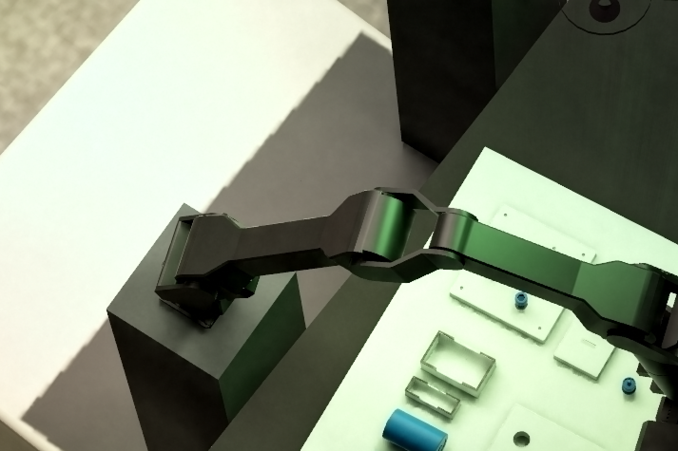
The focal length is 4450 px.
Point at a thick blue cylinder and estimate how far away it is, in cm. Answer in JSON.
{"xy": [416, 428], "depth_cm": 442.6}
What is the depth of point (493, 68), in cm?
479.1
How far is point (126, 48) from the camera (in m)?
5.259
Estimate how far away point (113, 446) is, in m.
5.095
